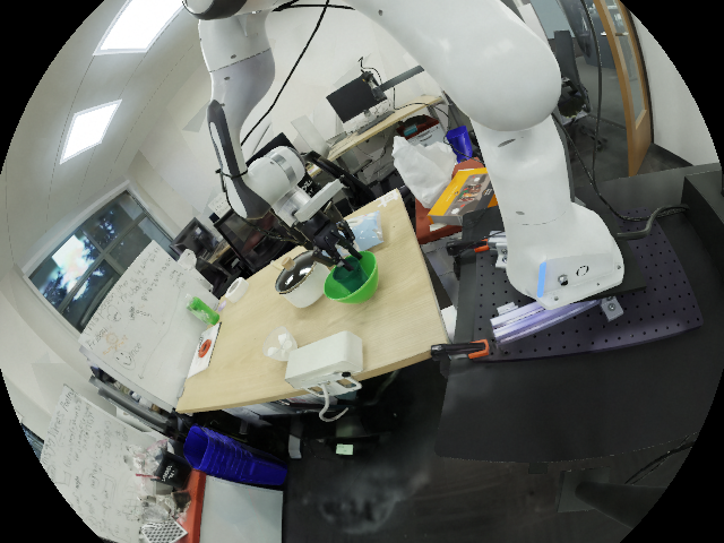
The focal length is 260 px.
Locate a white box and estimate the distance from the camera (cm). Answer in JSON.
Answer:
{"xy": [332, 352], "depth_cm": 49.6}

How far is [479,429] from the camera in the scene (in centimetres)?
32.2

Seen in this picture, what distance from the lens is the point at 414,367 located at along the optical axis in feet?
4.09

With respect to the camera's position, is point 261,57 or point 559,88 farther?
point 261,57

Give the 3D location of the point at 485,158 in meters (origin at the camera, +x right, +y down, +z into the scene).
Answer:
(0.155, -0.141, 0.276)

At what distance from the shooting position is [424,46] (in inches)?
6.12

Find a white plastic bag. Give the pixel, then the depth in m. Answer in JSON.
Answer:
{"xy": [436, 172], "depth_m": 1.052}

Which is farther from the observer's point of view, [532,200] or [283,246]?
[283,246]

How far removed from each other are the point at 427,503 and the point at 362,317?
87.9 centimetres

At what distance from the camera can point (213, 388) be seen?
762 millimetres

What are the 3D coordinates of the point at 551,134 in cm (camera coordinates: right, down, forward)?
(22.3, -16.2, 21.6)

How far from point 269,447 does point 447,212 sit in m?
1.70

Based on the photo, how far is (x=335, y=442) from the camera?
3.787 ft

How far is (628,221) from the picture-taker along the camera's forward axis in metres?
0.33

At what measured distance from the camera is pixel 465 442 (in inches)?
12.54

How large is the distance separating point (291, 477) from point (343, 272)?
1.30 meters

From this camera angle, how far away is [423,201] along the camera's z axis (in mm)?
1094

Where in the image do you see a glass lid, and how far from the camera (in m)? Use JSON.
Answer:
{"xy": [292, 279], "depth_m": 0.725}

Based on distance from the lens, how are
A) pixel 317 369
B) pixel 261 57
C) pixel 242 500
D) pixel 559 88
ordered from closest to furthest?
pixel 559 88 → pixel 261 57 → pixel 317 369 → pixel 242 500

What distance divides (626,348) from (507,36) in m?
0.44
